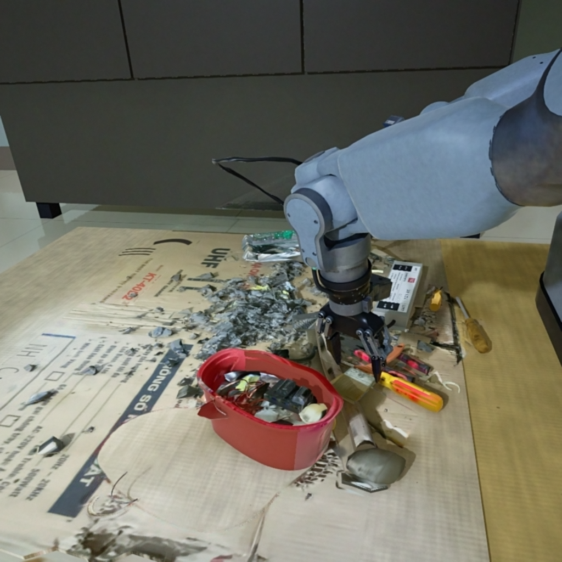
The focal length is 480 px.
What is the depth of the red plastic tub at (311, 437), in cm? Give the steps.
True size ≈ 18.7 cm
Opposite edges: (198, 384), (331, 432)
Size in the image = √((331 - 198)² + (432 - 384)²) = 141 px
Distance = focal length · true size / size in the image = 480 · 18.7 / 141 = 63.7 cm
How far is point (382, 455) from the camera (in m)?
0.612
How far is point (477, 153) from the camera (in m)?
0.335
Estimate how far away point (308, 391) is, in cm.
63.8
